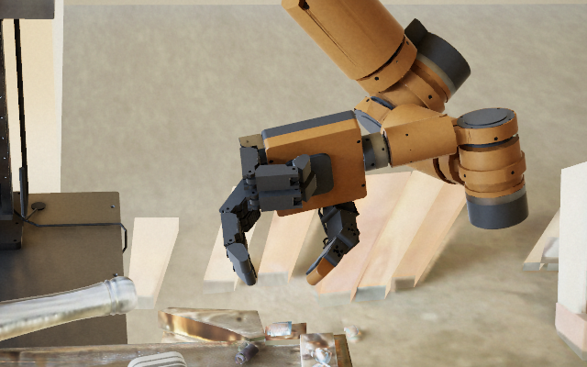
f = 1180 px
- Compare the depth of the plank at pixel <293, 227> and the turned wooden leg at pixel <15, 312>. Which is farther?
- the plank
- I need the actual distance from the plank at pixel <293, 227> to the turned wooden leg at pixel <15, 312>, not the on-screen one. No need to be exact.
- 1.6m
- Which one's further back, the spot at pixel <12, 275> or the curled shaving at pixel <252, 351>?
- the spot at pixel <12, 275>
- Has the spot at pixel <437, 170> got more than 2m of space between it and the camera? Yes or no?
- no
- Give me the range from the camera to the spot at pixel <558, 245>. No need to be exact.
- 3.0m
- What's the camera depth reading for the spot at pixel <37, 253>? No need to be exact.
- 2.1m
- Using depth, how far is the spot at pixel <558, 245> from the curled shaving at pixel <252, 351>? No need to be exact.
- 1.7m
